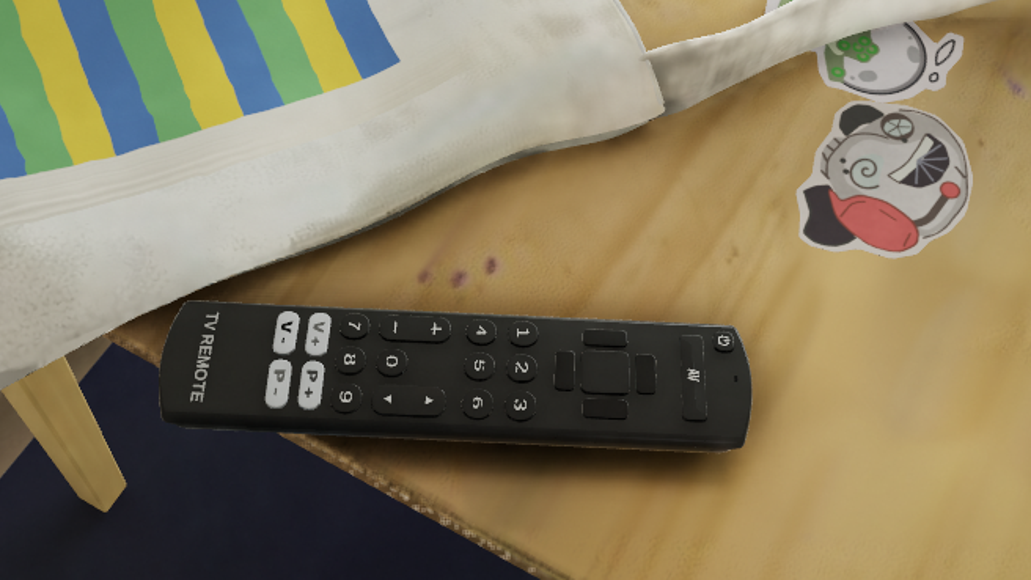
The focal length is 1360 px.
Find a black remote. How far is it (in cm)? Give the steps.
Position in the image: (310, 367)
Endpoints: (160, 363), (752, 390)
Size in pixels = sqrt((752 - 160)^2 + (390 - 363)^2) = 593 px
True size ≈ 15.7 cm
Distance from the camera = focal length * true size / size in pixels = 1360 * 15.7 / 593 = 36.0 cm
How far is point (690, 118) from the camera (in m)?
0.427
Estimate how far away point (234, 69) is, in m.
0.424
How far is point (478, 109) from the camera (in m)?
0.401
